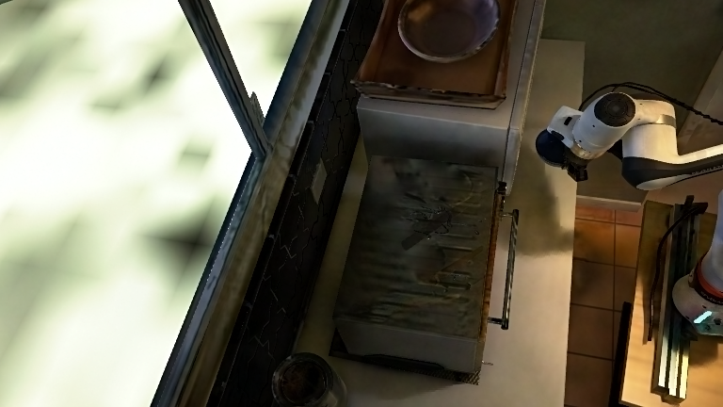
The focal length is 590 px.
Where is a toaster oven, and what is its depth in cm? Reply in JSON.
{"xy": [396, 294], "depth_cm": 121.0}
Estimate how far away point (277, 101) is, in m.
1.42
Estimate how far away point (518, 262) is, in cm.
148.8
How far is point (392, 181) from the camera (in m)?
1.36
